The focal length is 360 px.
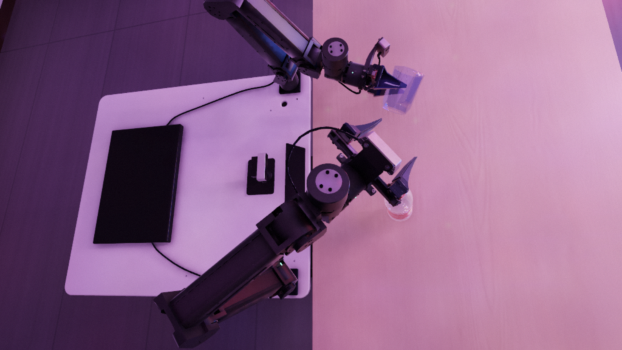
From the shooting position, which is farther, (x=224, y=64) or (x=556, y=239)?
(x=224, y=64)

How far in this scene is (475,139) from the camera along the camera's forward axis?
0.94 metres

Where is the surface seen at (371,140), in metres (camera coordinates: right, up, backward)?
(0.090, 0.052, -0.530)

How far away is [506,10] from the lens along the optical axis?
101.4cm

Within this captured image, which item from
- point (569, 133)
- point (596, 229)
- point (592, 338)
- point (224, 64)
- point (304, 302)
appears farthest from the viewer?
point (224, 64)

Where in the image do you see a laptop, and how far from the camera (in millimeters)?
(139, 154), 1152 millimeters

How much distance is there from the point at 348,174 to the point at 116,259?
34.28 inches

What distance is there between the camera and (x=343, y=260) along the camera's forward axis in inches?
36.98

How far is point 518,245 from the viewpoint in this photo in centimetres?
84.4

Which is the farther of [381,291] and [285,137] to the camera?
[285,137]

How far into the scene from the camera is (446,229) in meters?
0.90

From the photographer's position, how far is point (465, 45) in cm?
101.7

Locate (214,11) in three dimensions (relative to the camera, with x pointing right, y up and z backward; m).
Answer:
(-0.221, 0.374, -0.812)

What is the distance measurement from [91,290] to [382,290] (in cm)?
86.9

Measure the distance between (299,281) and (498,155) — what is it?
0.61 meters

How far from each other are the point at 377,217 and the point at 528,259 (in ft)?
1.18

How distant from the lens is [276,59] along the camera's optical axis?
95.6cm

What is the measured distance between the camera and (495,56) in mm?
985
